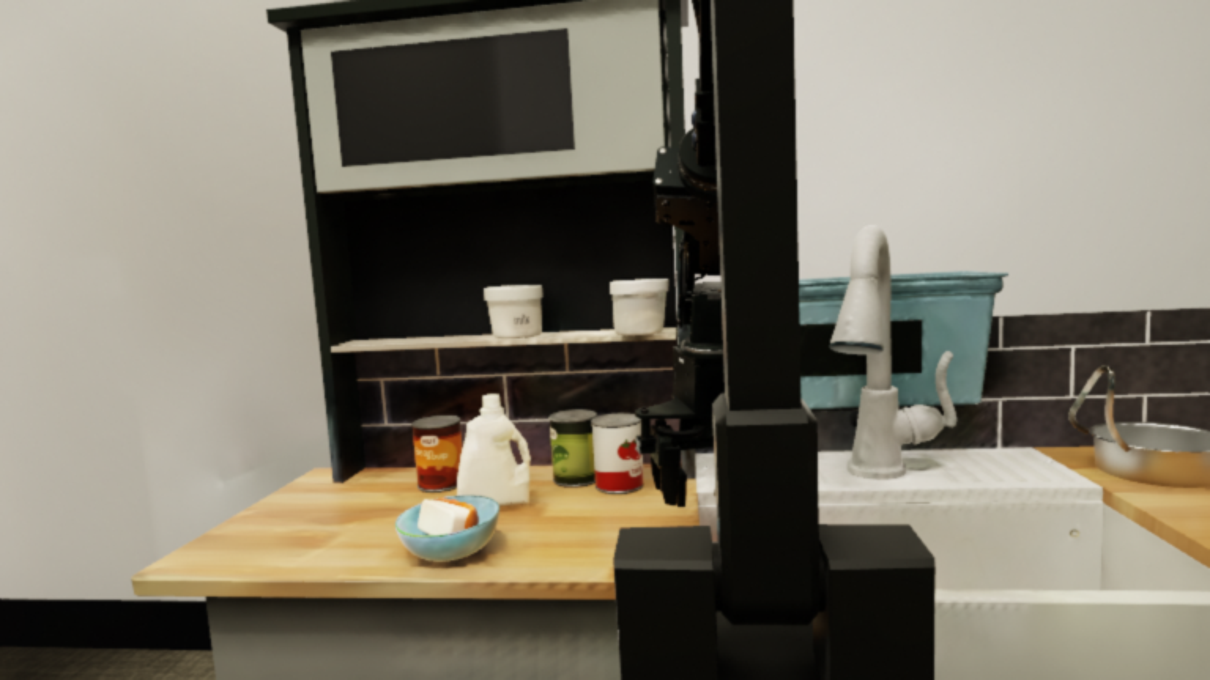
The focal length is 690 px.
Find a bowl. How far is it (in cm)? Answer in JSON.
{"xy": [426, 550], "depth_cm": 45.8}
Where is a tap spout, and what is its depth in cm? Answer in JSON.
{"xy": [873, 268], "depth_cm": 51.3}
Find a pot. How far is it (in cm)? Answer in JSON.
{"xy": [1133, 450], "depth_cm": 55.0}
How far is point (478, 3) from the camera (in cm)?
58.6
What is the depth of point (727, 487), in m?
0.196
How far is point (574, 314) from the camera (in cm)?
67.1
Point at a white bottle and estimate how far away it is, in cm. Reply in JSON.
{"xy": [481, 476], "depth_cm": 56.3}
